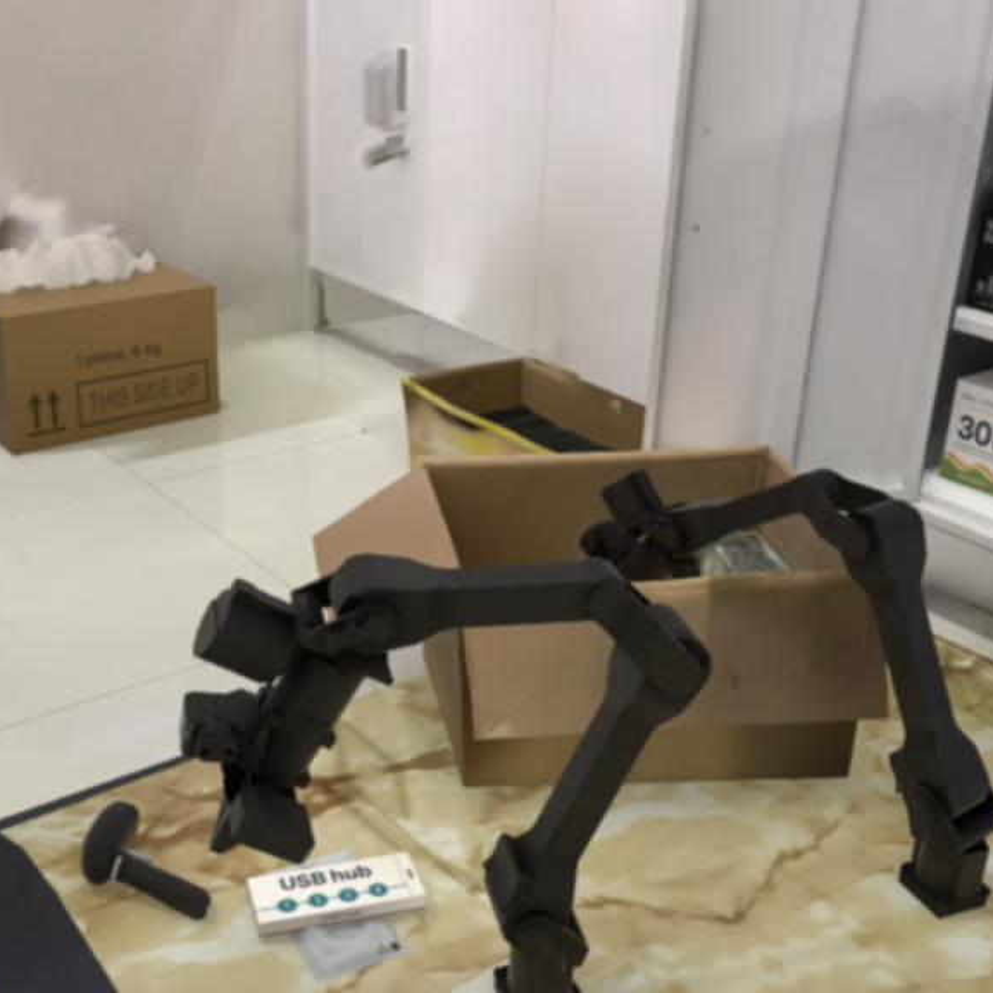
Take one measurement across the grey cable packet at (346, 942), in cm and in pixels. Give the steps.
Real size ≈ 9.3 cm
Endpoints: (303, 957), (392, 928)
Apparent size = sqrt((392 - 303)^2 + (957 - 928)^2) = 94 px
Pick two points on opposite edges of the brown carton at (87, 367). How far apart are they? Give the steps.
Real size ≈ 40.6 cm
Endpoints: (60, 238), (102, 437)
Apparent size = sqrt((102 - 60)^2 + (437 - 238)^2) = 203 px
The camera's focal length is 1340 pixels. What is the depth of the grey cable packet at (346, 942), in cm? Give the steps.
Distance from the camera = focal length * real size / apparent size = 1340 * 9.3 / 94 = 132.6 cm
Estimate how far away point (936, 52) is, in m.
1.661
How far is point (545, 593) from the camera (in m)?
1.032
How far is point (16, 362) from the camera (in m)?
2.391
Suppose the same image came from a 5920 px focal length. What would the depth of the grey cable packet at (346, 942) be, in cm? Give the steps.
Distance from the camera = focal length * real size / apparent size = 5920 * 9.3 / 94 = 585.7 cm
